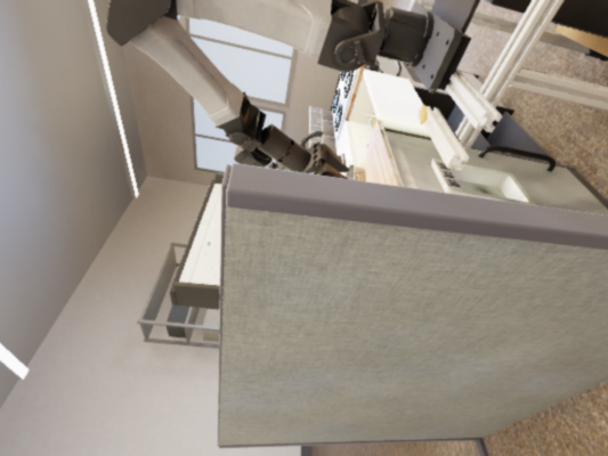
What's the camera depth reading for the surface at (301, 0)? ~42 centimetres.
Do you think the surface at (370, 446) or the surface at (450, 90) is closer to the camera? The surface at (450, 90).
Going by depth from the camera, is the surface at (484, 412) the nearer one relative to the surface at (270, 22)? (yes/no) No.
